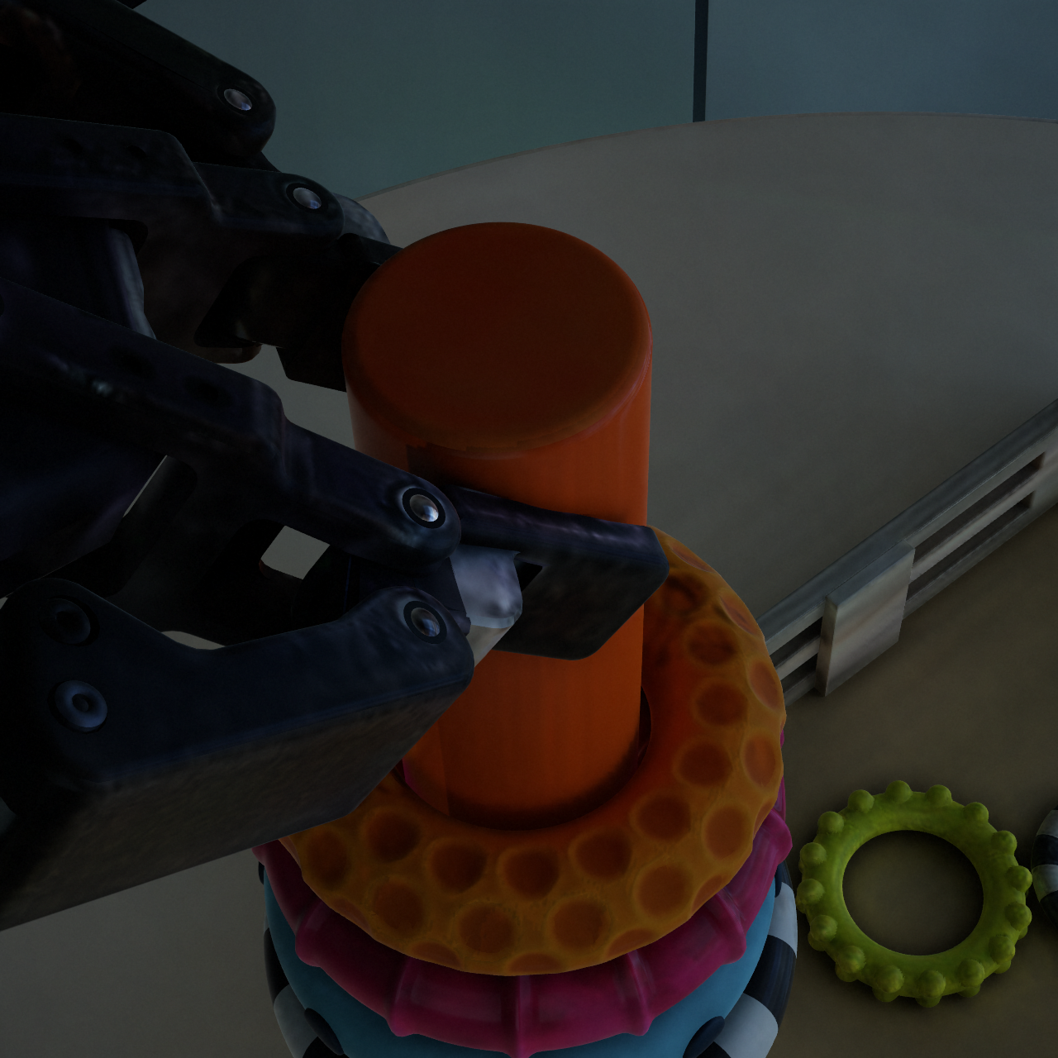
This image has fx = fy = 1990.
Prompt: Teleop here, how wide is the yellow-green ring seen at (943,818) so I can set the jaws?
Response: ~64 millimeters.

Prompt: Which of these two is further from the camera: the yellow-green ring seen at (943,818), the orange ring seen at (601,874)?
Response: The yellow-green ring.

